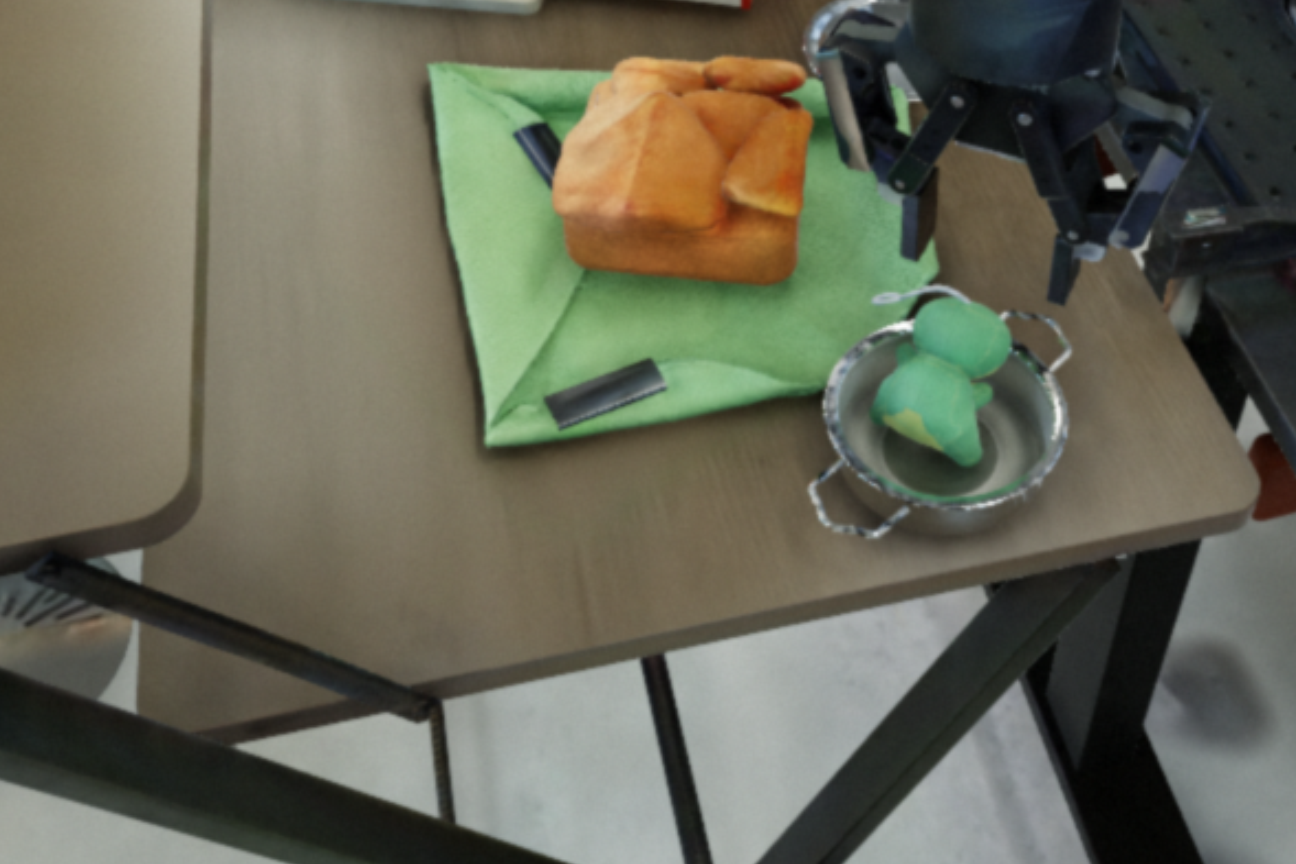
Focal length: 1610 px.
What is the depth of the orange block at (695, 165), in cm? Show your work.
Real size ≈ 11.0 cm
Edge pixels: (561, 153), (805, 176)
Apparent size = √((805 - 561)² + (176 - 153)²) = 245 px
Depth = focal length × real size / apparent size = 1610 × 11.0 / 245 = 72.3 cm
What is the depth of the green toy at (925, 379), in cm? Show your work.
Real size ≈ 6.4 cm
Edge pixels: (910, 437), (951, 288)
Apparent size = √((951 - 910)² + (437 - 288)²) = 155 px
Depth = focal length × real size / apparent size = 1610 × 6.4 / 155 = 66.5 cm
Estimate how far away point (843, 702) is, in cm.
136.8
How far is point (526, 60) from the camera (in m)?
0.864
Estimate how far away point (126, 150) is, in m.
0.622
